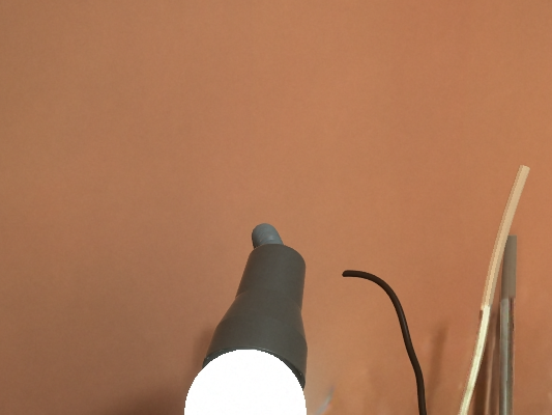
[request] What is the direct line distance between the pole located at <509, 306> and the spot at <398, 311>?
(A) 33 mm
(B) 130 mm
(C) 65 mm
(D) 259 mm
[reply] D
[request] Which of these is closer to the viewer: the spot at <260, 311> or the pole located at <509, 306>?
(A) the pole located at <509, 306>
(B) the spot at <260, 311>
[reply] B
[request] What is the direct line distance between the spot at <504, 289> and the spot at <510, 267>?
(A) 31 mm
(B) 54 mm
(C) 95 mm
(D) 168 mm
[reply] A
